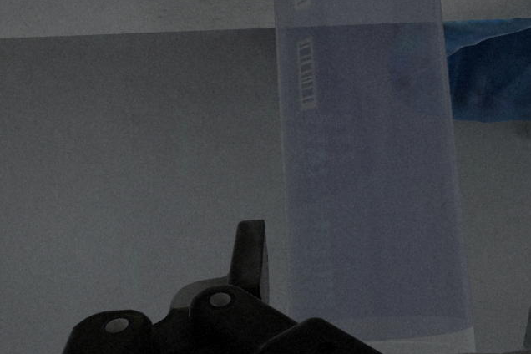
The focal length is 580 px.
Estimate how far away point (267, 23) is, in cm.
41.0
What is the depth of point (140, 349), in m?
0.100
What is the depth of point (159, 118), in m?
0.660
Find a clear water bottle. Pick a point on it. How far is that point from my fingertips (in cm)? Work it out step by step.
Where the fingertips would meet: at (409, 220), depth ≈ 17.3 cm
Clear water bottle: at (376, 128), depth ≈ 21.1 cm
Forward = object depth - fingertip depth = 21.1 - 17.3 = 3.8 cm
Right of the fingertips ≈ -0.6 cm
Down from the fingertips ≈ -2.9 cm
Distance = sqrt(forward^2 + right^2 + down^2) = sqrt(3.8^2 + (-0.6)^2 + (-2.9)^2) = 4.8 cm
